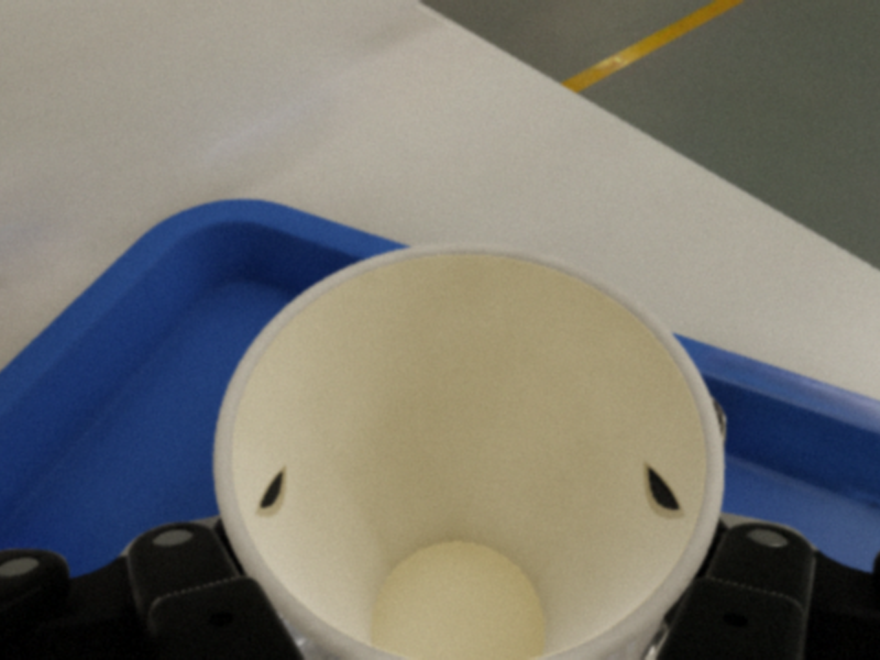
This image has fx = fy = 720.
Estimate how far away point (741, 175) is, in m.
1.580
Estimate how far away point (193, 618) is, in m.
0.073
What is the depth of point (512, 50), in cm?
190.1
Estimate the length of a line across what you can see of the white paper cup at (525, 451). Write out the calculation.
Real span ≈ 7.7 cm
Edge pixels: (214, 451), (723, 451)
Span in the image = 723 - 214 = 509 px
